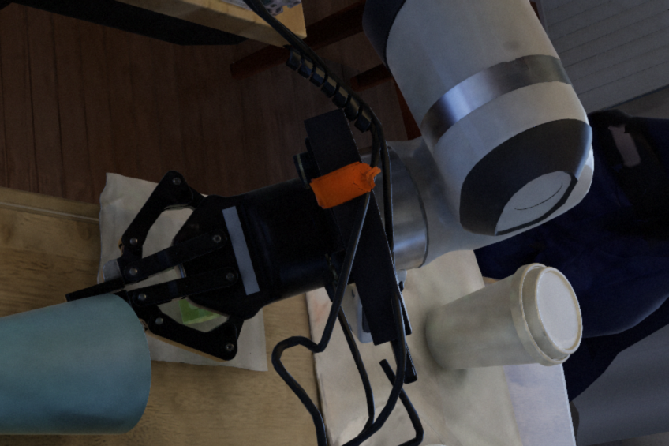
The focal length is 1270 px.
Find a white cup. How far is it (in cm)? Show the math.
Pixel: (483, 321)
Edges: (467, 294), (486, 366)
Size in the image = sqrt((486 - 467)^2 + (366 - 294)^2) = 74 px
Physical size: about 6.6 cm
Distance = focal length * physical size / size in the image = 1270 * 6.6 / 74 = 113.3 cm
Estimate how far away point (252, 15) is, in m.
1.158
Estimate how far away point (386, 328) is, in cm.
73.6
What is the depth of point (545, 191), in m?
0.767
